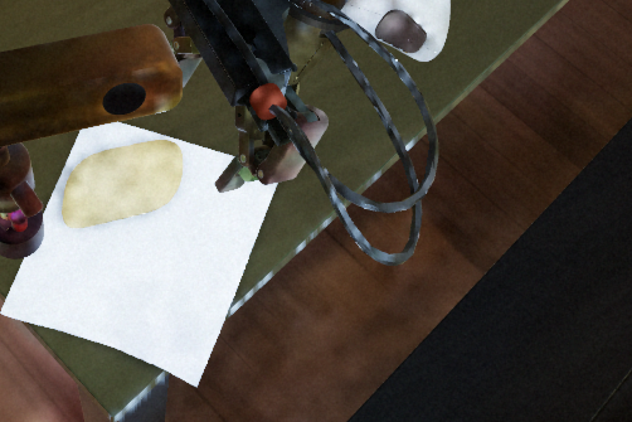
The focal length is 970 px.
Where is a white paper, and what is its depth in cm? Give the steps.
Position in the image: (146, 292)
Endpoints: (46, 208), (239, 282)
Size in pixels = sqrt((239 - 46)**2 + (282 - 208)**2) = 207 px
True size ~ 16.2 cm
Distance = focal length * true size / size in pixels = 970 * 16.2 / 207 = 75.9 cm
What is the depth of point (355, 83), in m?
0.843
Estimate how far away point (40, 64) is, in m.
0.423
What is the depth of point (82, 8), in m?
0.866
